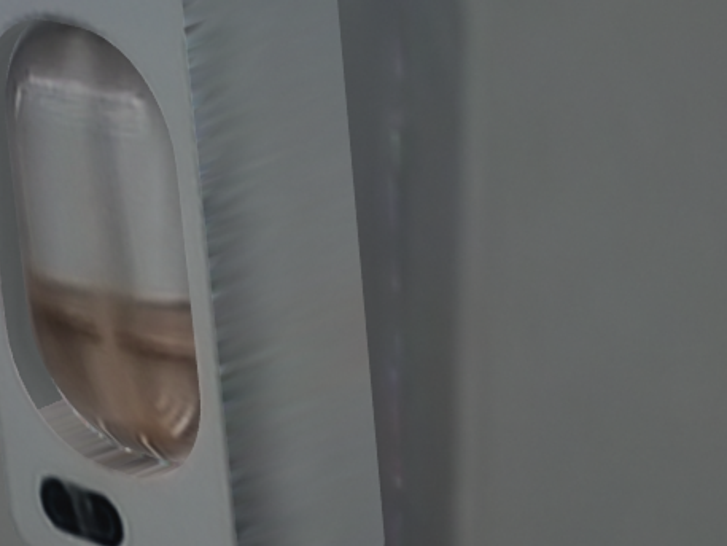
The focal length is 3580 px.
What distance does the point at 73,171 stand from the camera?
1.948ft

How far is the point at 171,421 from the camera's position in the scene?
0.60 metres

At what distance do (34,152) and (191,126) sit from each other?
0.04 metres

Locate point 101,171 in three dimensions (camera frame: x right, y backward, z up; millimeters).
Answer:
(-43, -589, 17)

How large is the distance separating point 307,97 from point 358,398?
0.06 meters

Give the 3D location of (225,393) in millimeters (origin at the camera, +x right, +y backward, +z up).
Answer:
(-23, -583, -20)

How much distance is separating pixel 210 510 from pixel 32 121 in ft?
0.23

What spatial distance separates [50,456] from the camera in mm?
624

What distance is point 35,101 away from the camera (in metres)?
0.60

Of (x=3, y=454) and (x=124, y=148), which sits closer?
(x=124, y=148)

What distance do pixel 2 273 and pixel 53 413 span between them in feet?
0.09

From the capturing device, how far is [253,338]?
0.59 m

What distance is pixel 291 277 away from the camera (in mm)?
590

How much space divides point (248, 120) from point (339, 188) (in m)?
0.03

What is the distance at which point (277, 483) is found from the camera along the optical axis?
59.6 centimetres

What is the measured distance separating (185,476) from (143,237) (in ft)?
0.14

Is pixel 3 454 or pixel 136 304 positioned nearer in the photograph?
pixel 136 304

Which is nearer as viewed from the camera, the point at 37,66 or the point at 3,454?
the point at 37,66

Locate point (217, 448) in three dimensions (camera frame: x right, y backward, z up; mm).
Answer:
(-24, -588, -29)

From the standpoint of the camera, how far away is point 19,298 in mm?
622

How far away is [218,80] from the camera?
1.868ft
